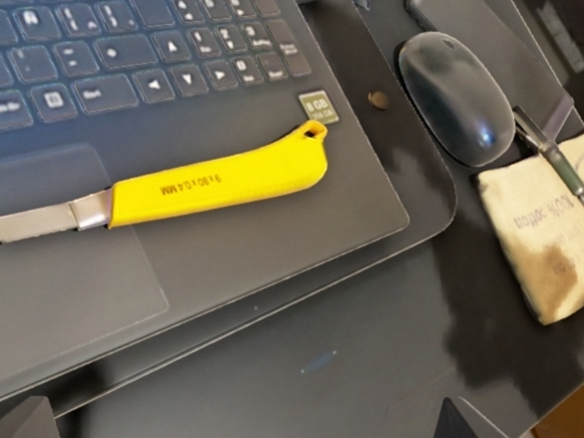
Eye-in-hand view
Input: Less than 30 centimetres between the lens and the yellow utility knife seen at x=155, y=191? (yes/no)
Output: Yes.
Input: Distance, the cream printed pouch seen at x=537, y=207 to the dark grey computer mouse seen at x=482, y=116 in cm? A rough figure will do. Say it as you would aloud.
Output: Seven centimetres.
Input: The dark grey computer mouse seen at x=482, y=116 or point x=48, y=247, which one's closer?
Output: Point x=48, y=247.
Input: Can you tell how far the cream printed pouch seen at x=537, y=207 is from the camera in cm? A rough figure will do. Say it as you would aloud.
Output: Thirty-nine centimetres.
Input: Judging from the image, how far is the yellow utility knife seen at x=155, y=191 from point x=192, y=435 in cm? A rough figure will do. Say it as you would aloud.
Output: Eleven centimetres.
